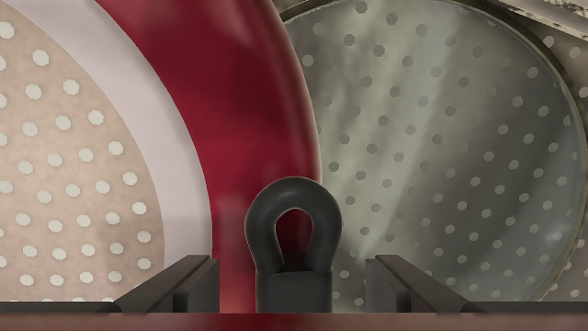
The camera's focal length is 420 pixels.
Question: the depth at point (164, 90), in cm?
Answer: Approx. 11.6 centimeters

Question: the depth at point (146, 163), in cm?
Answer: Approx. 12.2 centimeters

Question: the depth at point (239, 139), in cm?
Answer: Approx. 12.4 centimeters

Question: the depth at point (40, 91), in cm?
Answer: Approx. 11.2 centimeters

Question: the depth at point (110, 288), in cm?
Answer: Approx. 13.6 centimeters

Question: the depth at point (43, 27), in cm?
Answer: Approx. 10.7 centimeters

